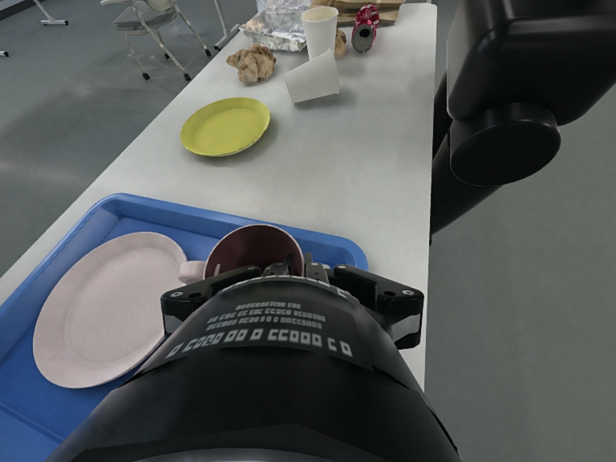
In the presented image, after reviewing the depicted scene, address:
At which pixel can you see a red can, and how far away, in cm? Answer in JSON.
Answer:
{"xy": [362, 35], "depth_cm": 54.1}

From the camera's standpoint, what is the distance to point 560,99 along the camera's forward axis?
0.281 meters

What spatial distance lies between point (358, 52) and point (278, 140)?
0.358m

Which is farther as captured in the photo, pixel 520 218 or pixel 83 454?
pixel 520 218

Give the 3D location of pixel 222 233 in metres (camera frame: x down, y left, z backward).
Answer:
(0.003, 0.124, -0.320)

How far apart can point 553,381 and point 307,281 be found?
4.081 ft

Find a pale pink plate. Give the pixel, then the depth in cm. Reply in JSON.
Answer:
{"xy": [104, 310], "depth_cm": 28.3}

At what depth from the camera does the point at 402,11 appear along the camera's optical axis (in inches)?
26.77

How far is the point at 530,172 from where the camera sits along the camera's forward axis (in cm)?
33.0

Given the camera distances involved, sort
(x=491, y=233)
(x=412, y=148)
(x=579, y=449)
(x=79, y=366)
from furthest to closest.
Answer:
1. (x=491, y=233)
2. (x=579, y=449)
3. (x=412, y=148)
4. (x=79, y=366)

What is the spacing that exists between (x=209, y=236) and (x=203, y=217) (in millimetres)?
31

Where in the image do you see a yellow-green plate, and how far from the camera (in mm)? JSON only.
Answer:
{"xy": [245, 122], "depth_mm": 465}

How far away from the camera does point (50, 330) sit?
0.879ft

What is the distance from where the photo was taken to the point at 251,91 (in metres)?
0.536

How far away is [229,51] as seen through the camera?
66.1cm

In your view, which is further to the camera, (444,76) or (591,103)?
(444,76)

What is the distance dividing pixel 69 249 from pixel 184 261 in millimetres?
187

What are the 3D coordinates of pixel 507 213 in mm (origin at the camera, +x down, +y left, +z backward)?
(-88, -1015, -1127)

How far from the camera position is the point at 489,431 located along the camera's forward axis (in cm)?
73.7

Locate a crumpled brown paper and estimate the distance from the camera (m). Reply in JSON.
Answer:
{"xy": [257, 70], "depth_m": 0.530}

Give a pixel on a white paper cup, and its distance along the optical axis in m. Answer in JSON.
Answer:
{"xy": [324, 28], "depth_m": 0.462}

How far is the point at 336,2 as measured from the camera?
0.663 meters
